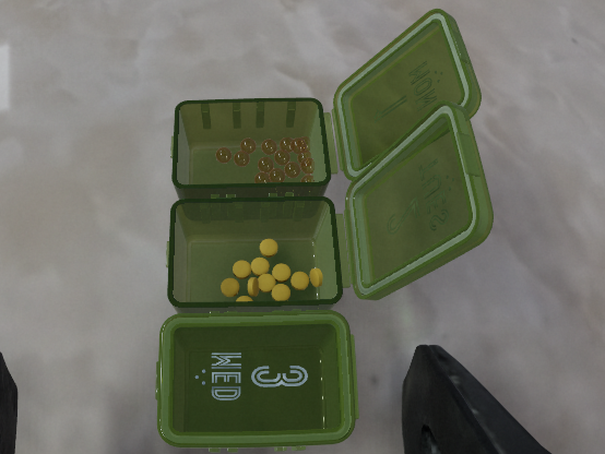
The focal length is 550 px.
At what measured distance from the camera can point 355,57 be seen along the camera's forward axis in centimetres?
18.0

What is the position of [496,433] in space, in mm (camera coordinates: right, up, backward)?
(31, -32, -78)

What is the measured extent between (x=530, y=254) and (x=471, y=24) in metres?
0.09

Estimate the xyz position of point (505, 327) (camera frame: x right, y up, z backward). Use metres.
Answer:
(0.057, -0.028, -0.145)

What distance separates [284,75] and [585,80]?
0.12 m

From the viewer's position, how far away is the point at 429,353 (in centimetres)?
10.1

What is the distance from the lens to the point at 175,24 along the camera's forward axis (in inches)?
7.10

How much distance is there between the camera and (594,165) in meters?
0.17

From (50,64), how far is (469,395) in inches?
6.48

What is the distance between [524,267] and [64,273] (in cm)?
13.2

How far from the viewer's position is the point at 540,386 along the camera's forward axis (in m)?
0.14

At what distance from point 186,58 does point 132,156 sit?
42 millimetres

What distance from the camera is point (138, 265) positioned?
142mm

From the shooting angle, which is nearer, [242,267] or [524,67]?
[242,267]

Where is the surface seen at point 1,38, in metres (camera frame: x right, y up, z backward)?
(-0.110, 0.072, -0.173)

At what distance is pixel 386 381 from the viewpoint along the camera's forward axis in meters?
0.14

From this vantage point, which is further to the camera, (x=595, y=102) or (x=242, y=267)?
(x=595, y=102)

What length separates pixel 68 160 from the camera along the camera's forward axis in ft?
0.50

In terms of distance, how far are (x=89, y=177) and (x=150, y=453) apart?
0.267 feet

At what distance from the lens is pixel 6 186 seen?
148 millimetres
